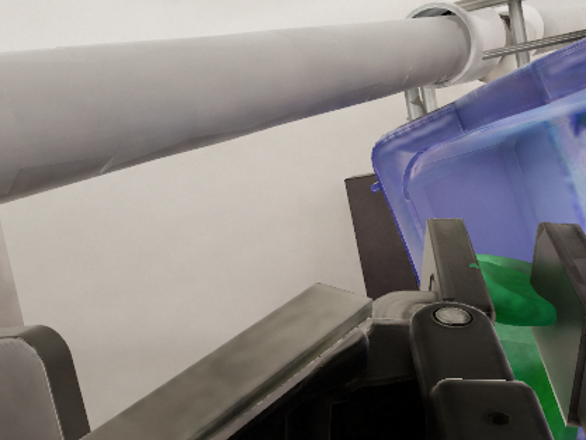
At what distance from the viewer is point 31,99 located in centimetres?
13.9

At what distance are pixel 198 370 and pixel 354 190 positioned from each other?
3.211 ft

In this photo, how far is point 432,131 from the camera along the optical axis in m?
0.28

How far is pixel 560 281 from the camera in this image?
15.2 cm

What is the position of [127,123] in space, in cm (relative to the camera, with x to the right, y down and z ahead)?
(-3.0, -1.8, 15.9)

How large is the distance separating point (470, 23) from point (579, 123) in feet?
0.18

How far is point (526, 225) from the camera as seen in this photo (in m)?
0.34

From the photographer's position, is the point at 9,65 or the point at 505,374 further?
the point at 9,65

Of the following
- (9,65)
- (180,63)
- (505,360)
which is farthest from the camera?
(180,63)

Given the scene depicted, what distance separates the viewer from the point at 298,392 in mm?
114

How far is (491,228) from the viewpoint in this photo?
1.066ft

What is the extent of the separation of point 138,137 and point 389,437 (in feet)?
0.24

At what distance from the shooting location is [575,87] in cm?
20.3

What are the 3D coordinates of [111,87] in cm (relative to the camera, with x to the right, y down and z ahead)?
(-3.2, -2.4, 15.6)

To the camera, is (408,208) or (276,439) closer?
(276,439)

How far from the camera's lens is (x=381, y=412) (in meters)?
0.12

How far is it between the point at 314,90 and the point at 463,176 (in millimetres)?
108

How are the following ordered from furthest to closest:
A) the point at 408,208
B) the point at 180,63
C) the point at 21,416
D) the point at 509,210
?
the point at 21,416, the point at 509,210, the point at 408,208, the point at 180,63

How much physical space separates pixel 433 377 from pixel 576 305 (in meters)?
0.04

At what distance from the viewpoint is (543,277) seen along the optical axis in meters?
0.17

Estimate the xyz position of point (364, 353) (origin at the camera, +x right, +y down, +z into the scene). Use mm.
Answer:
(10, 18, 122)

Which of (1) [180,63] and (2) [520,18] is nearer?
(1) [180,63]

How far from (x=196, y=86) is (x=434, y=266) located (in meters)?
0.06
